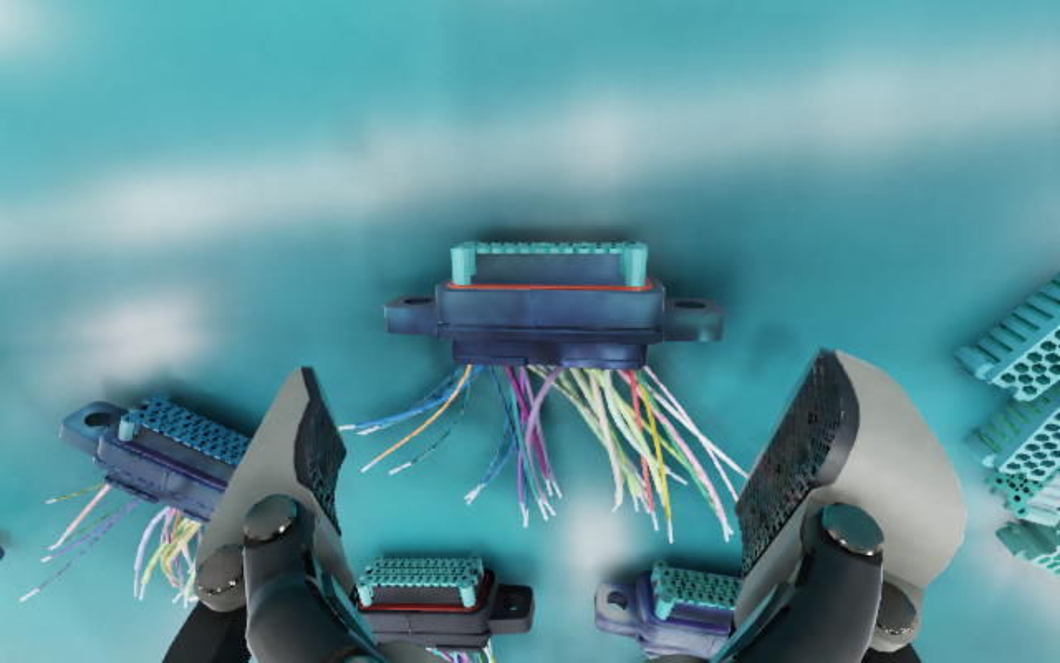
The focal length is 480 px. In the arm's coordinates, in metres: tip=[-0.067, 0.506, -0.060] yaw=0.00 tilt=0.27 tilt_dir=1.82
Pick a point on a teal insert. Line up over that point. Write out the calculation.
Teal insert: at (636, 275)
Spot straight below the gripper: (555, 321)
Error right in the image ≈ 0.021 m
Error up in the image ≈ 0.021 m
Image right, in the arm's axes = (cos(yaw), sin(yaw)) = (cos(0.00), sin(0.00)) = (1.000, 0.000)
Image up, in the arm's axes = (-sin(yaw), cos(yaw)) = (0.000, 1.000)
Move = error right × image right + error up × image up = 0.021 × (1.000, 0.000) + 0.021 × (0.000, 1.000) = (0.021, 0.021) m
Target = tip + move = (-0.067, 0.506) + (0.021, 0.021) = (-0.046, 0.527) m
Length of the move = √(0.021² + 0.021²) = 0.030 m
Lined up already (within 0.02 m)? 0.030 ≥ 0.02, so no
